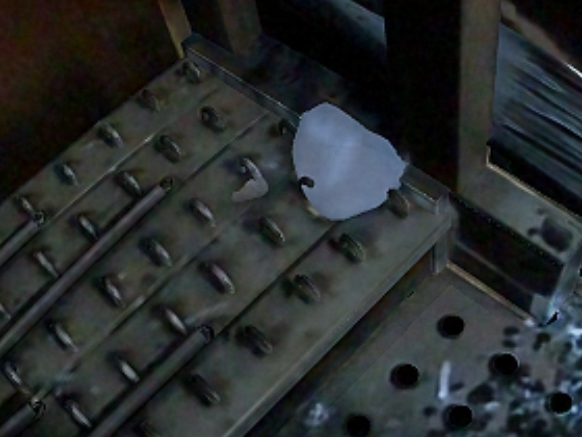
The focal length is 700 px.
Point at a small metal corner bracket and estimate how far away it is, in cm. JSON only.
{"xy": [485, 232], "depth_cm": 47.5}
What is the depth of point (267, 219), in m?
0.469
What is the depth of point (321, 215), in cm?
49.2
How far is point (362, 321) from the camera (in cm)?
50.0
